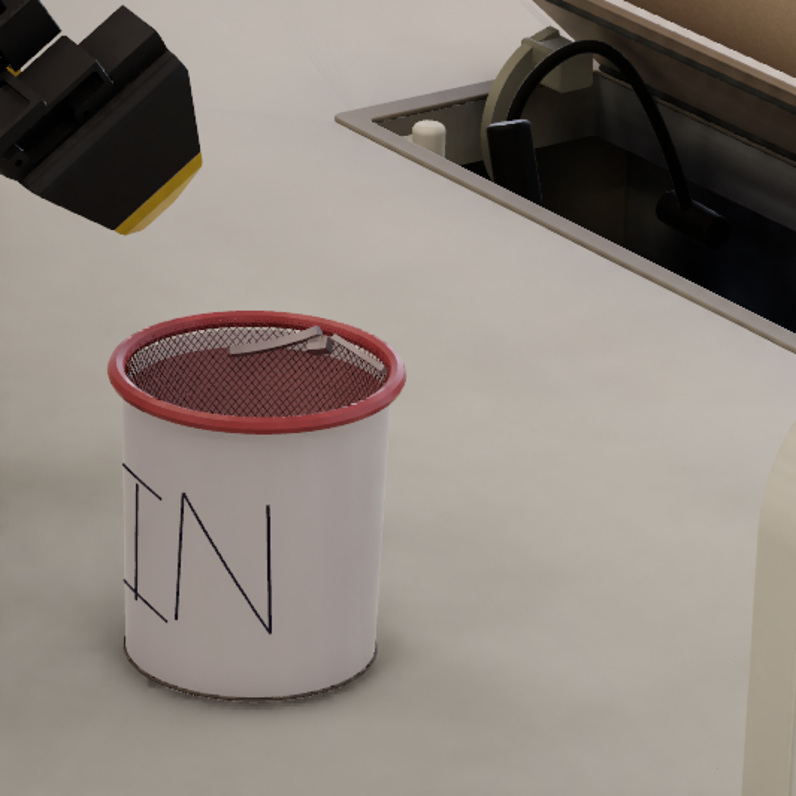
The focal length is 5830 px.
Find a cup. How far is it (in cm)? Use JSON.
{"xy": [266, 429], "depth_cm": 176.6}
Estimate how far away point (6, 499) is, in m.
1.944
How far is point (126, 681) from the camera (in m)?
1.819
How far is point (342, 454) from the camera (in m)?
1.786
